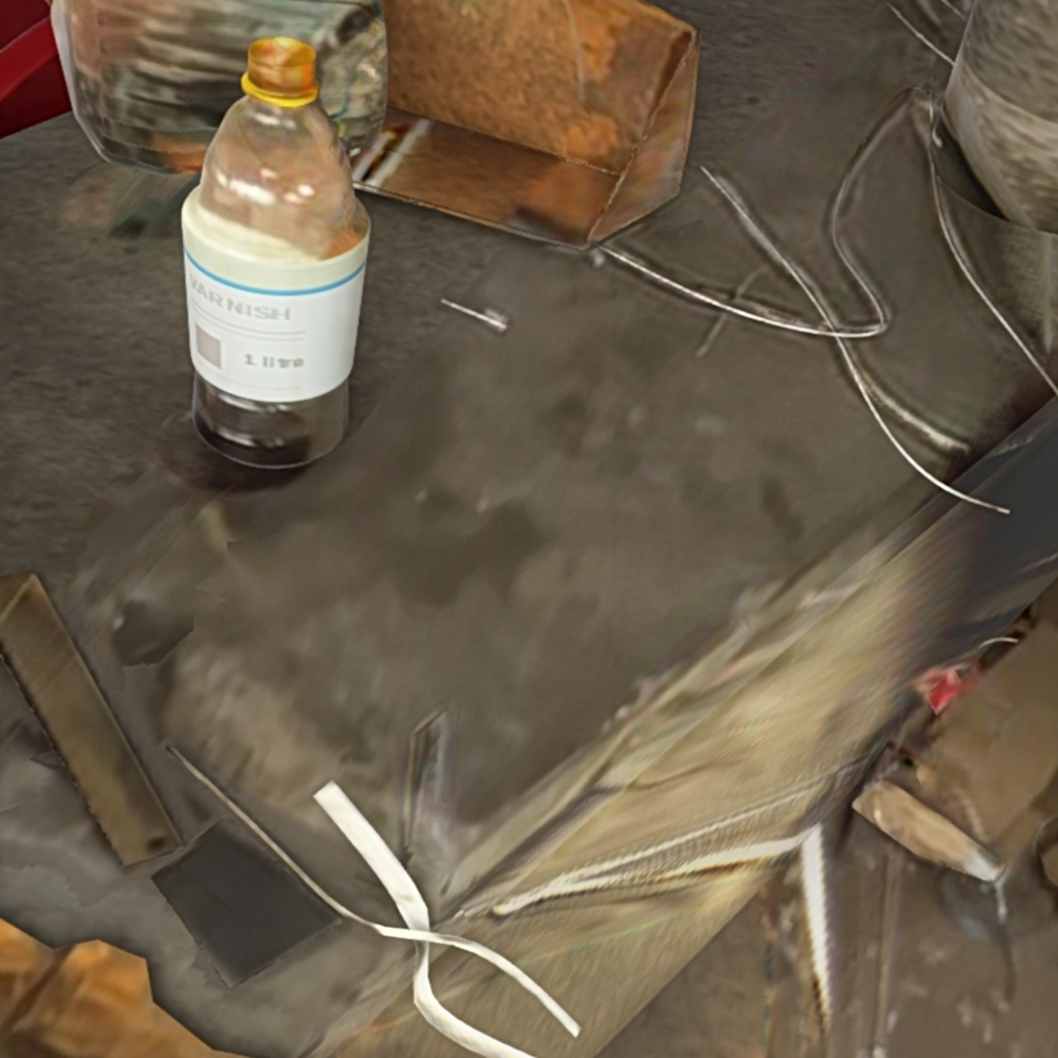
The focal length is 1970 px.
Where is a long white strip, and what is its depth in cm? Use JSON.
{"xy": [442, 1018], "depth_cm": 85.5}
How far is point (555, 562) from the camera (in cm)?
106.1
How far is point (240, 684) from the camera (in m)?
0.955
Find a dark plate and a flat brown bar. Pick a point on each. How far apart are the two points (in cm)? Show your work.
Dark plate: pixel (244, 895), depth ≈ 85.7 cm
Flat brown bar: pixel (124, 781), depth ≈ 89.2 cm
Offset in the image plane ≈ 7.8 cm
Depth offset = 89.2 − 85.7 = 3.5 cm
Total distance = √(offset in the image plane² + depth offset²) = √(7.8² + 3.5²) = 8.5 cm
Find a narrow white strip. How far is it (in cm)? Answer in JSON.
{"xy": [568, 1021], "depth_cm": 83.8}
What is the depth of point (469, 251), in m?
1.283
